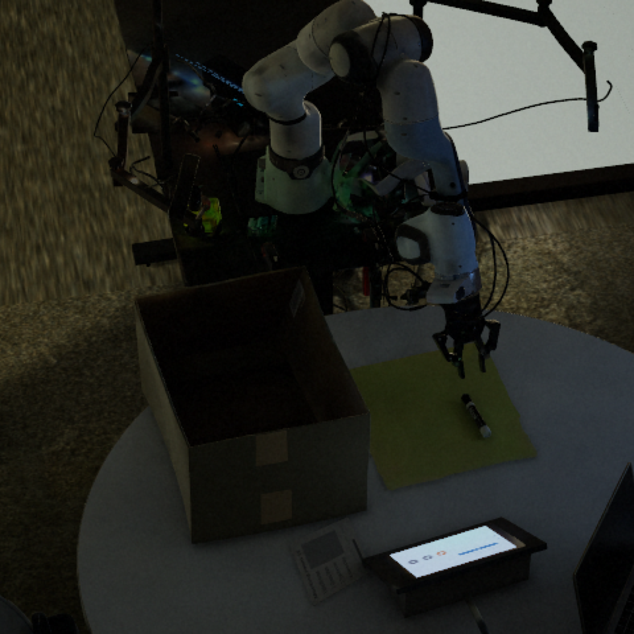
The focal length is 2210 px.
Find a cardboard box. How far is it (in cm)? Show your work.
Location: (227, 388)
Edge pixels: (231, 278), (281, 529)
Size in the image = √((281 - 231)² + (529 - 278)²) = 256 px
Actual size ≈ 53.5 cm
Depth = focal length · actual size / size in the image = 2210 · 53.5 / 256 = 461.9 cm
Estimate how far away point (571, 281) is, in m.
5.903
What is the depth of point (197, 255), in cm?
481.5
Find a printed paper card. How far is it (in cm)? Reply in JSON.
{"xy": [315, 554], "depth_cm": 424.2}
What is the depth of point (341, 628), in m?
4.102
